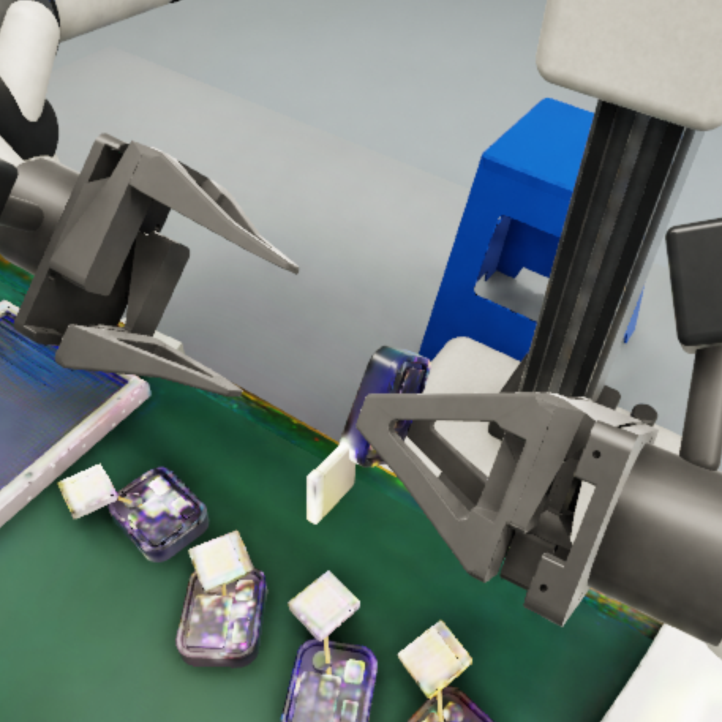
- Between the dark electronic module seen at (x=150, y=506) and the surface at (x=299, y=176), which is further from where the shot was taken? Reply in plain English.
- The surface at (x=299, y=176) sits farther back.
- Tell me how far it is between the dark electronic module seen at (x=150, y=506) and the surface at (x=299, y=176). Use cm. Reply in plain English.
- I'd say 167.3 cm.
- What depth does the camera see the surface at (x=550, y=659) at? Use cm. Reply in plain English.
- Somewhere near 37.8 cm.
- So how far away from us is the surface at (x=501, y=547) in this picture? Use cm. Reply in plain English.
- Around 25.3 cm.
